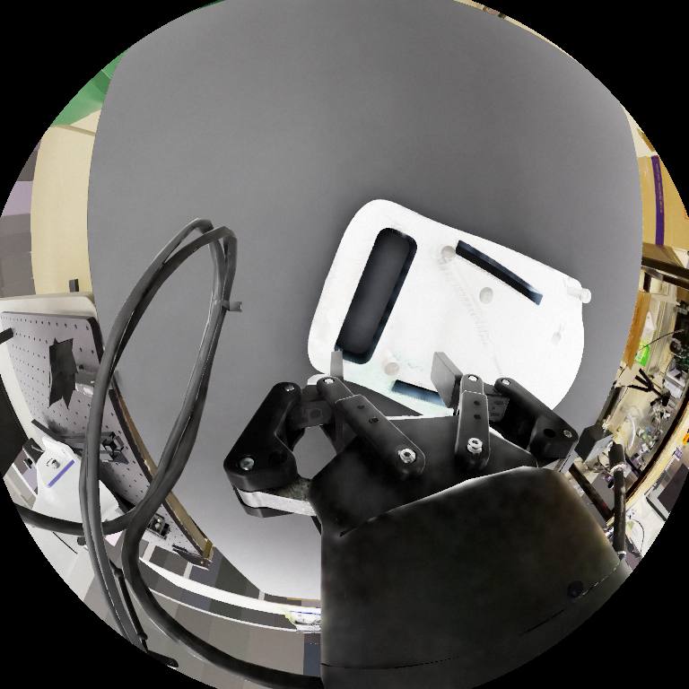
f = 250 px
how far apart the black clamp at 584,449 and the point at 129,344 Best guess: 63.0 cm.
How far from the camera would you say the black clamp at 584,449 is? Roughly 24.9 cm from the viewpoint.
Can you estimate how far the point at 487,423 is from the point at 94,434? Just about 10.7 cm.
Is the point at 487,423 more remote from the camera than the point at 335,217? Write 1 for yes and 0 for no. 0
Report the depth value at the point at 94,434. Approximately 2.1 cm.
